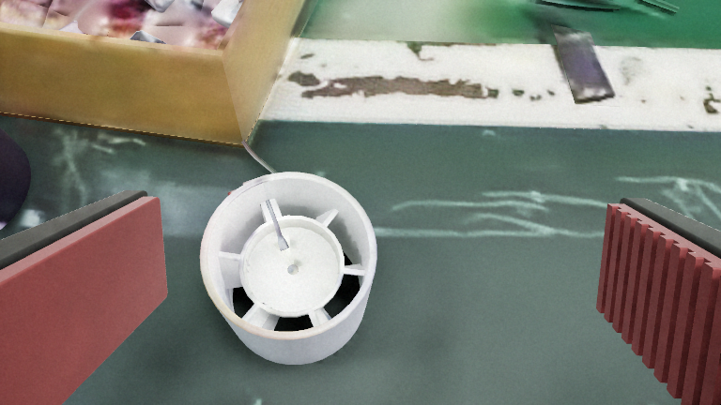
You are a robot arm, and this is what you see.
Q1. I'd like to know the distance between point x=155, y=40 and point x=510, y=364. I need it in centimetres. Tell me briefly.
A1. I get 19.9 cm.

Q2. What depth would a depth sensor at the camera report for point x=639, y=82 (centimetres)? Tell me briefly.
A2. It's 28.1 cm away.

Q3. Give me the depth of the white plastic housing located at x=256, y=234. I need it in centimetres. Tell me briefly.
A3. The white plastic housing located at x=256, y=234 sits about 19.4 cm away.

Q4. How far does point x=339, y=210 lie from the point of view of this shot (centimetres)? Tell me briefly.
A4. Approximately 19.7 cm.

